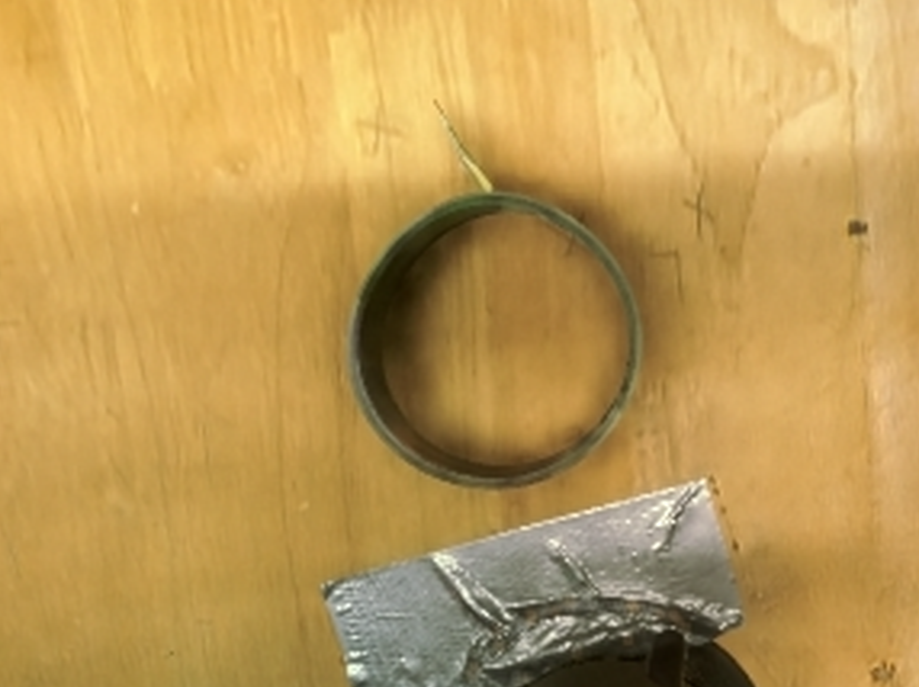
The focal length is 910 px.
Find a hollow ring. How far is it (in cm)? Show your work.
Pixel: (400, 245)
Edge pixels: (437, 478), (554, 206)
Apparent size = √((554 - 437)² + (478 - 206)²) = 296 px
Physical size ≈ 8.1 cm
Depth = focal length · physical size / apparent size = 910 · 8.1 / 296 = 24.9 cm
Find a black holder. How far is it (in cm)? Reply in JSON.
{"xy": [480, 637], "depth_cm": 28.8}
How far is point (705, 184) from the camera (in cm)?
27.1
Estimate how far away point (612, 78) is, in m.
0.27
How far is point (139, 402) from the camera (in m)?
0.28
